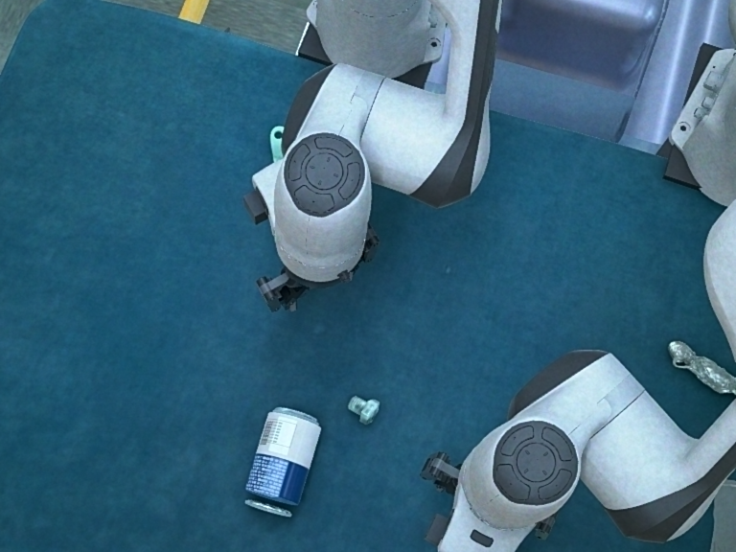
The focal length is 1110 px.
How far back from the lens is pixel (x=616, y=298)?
1.38 metres.
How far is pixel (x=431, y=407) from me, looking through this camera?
1.33 metres.
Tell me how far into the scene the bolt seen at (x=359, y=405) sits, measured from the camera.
1.30 metres.
